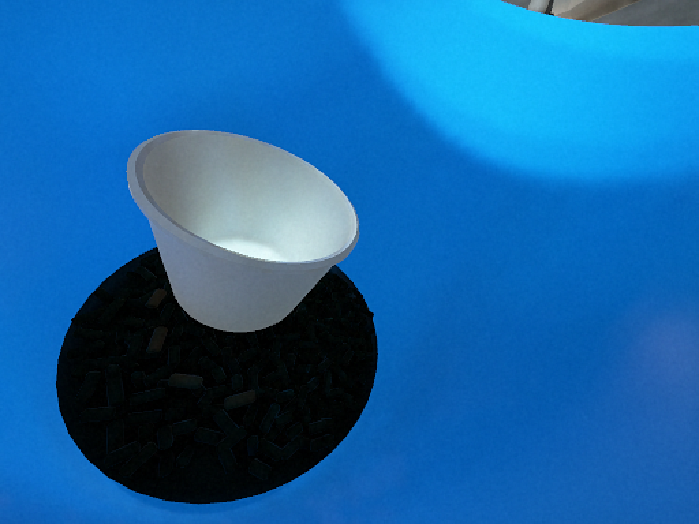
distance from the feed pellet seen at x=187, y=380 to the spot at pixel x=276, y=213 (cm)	9.5
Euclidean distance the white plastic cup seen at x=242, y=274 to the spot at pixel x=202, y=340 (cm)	6.3
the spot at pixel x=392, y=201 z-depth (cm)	15.0
